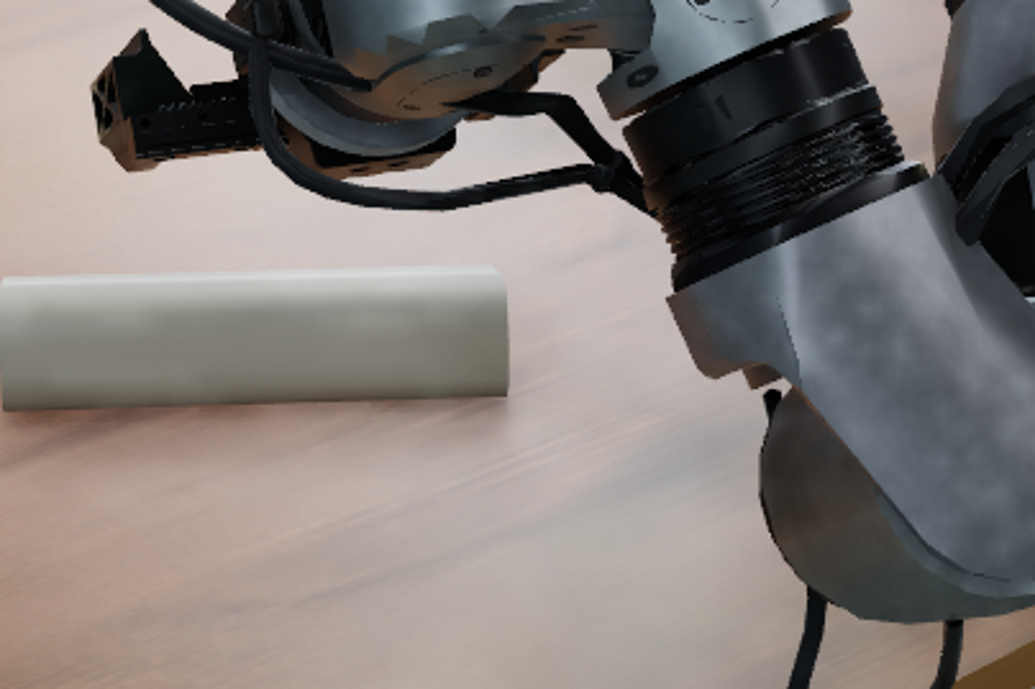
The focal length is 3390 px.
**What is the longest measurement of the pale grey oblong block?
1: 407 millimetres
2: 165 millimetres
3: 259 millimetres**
2: 165 millimetres

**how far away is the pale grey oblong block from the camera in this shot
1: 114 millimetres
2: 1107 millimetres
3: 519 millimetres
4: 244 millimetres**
2: 1107 millimetres

